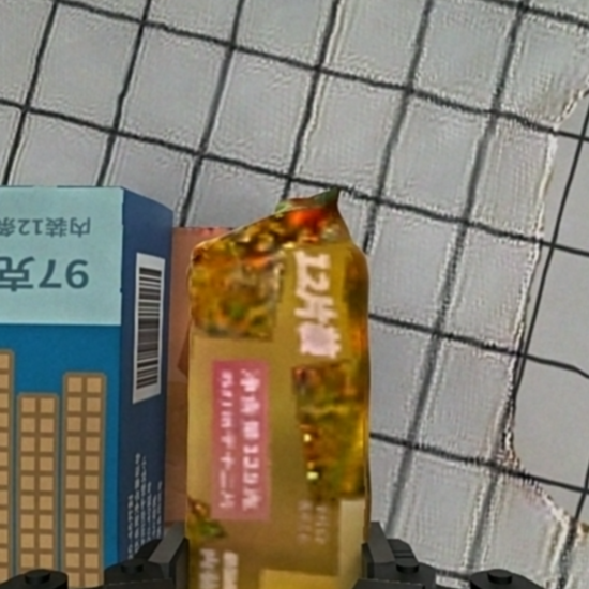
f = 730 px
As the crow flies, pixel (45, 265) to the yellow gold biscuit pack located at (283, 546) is 10.1 centimetres.
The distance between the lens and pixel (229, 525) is 17.6 centimetres.
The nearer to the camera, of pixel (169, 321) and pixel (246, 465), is pixel (246, 465).
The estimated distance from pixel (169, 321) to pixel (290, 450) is 9.3 centimetres.
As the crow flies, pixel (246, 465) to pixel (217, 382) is 2.1 centimetres.
